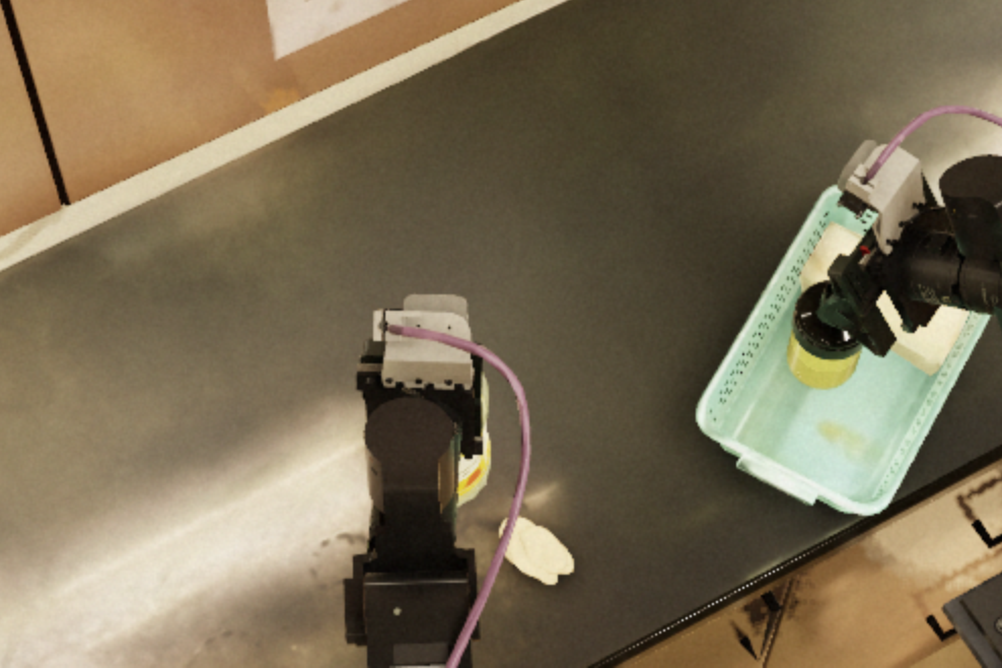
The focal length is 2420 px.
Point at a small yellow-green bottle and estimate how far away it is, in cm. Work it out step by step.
Location: (802, 362)
Edges: (787, 354), (852, 373)
Apparent size = √((852 - 787)² + (373 - 354)²) = 68 px
Physical size ≈ 5.7 cm
Distance from the camera = focal length · physical size / apparent size = 2420 · 5.7 / 68 = 202.9 cm
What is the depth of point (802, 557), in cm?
204.1
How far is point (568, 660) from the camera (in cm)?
200.6
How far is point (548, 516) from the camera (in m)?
2.069
